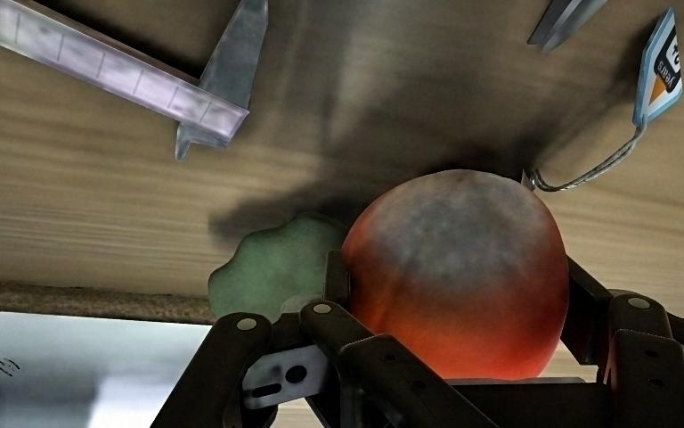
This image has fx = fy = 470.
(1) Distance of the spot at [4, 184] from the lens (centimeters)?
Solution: ~17.8 cm
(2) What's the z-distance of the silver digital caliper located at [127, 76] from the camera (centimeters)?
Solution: ~13.1 cm
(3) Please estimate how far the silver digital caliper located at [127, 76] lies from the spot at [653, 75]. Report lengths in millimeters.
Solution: ~149 mm
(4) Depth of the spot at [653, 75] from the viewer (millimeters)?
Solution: ~134 mm
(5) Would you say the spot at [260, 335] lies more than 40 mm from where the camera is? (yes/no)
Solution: Yes
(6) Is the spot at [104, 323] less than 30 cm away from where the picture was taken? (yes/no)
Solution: Yes
